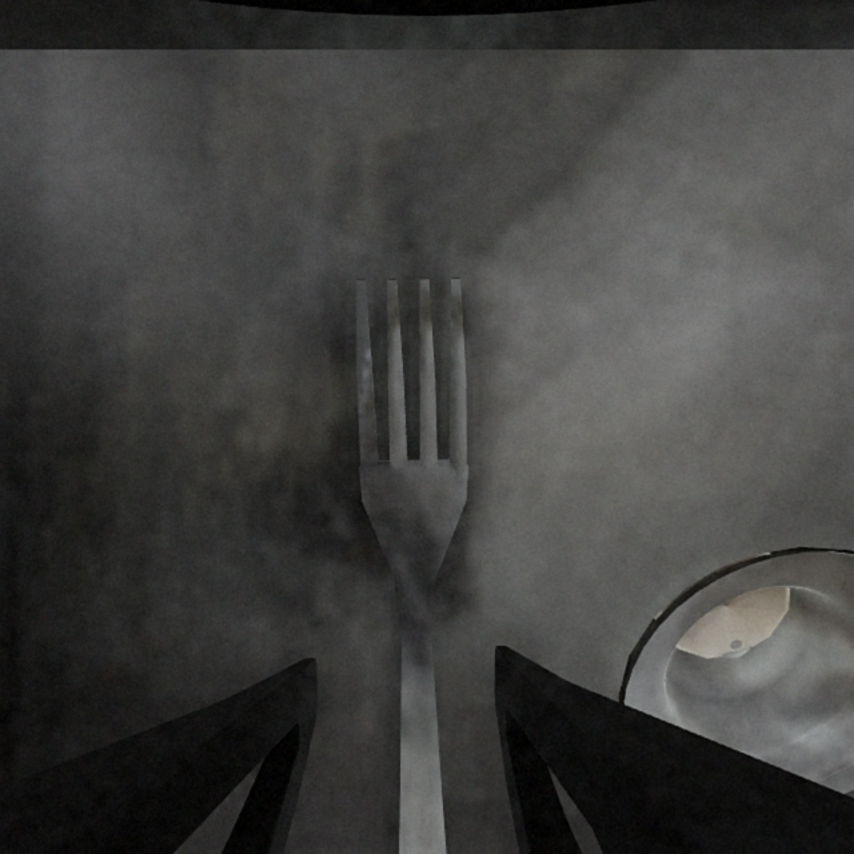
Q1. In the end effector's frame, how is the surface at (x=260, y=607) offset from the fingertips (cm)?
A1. Shift 3.8 cm left, 1.4 cm up and 0.8 cm forward.

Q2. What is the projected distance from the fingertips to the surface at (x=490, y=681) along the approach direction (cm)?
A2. Something like 1.8 cm.

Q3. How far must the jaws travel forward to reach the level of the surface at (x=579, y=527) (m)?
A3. Approximately 0.010 m.

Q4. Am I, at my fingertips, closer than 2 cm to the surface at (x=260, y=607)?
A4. no

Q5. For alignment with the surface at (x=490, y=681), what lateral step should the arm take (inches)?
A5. Just about 0.9 in right.

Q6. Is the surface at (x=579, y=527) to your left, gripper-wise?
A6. no

